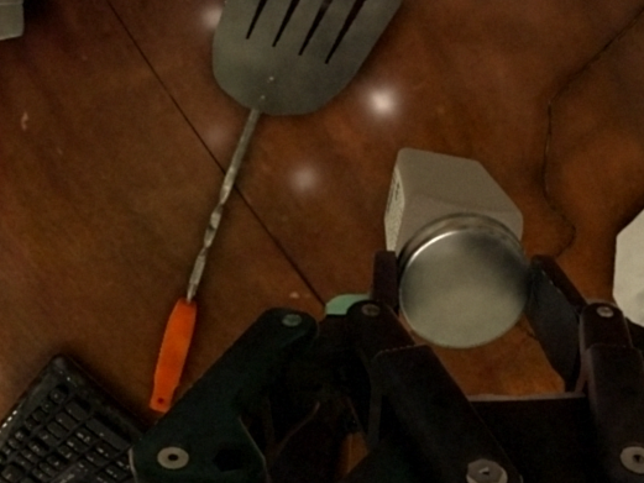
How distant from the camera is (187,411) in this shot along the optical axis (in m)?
0.09

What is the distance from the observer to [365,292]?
11.38 inches

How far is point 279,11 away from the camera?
208mm

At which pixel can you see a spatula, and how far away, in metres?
[297,90], 0.238 metres

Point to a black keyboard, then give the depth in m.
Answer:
[72, 471], 0.374 m

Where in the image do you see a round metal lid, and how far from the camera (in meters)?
[460, 279], 0.150 meters

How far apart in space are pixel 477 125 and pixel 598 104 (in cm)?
6.7

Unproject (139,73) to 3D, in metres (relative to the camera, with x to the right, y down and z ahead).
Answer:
(-0.099, -0.087, 0.251)

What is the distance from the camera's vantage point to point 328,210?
0.27 metres

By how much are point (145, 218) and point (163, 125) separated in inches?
2.22

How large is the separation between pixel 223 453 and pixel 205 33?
21.6 centimetres

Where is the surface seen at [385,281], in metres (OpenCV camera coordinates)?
(0.017, 0.011, 0.140)

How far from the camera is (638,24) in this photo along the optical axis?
8.25 inches

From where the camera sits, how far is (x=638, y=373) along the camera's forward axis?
0.277 feet

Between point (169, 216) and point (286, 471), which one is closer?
point (286, 471)

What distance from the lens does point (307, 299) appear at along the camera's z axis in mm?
295

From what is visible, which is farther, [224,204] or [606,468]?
[224,204]

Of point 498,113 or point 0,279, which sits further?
point 0,279

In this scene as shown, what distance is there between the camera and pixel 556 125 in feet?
0.78

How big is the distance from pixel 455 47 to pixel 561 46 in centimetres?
5.5
